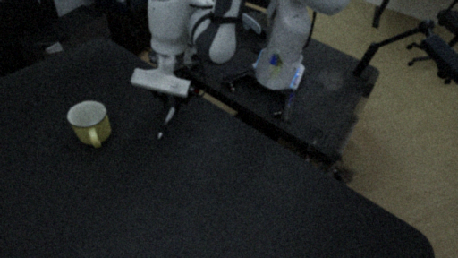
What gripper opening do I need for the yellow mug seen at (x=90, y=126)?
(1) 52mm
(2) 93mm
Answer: (2)
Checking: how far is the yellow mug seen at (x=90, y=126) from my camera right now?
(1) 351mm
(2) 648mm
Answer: (2)
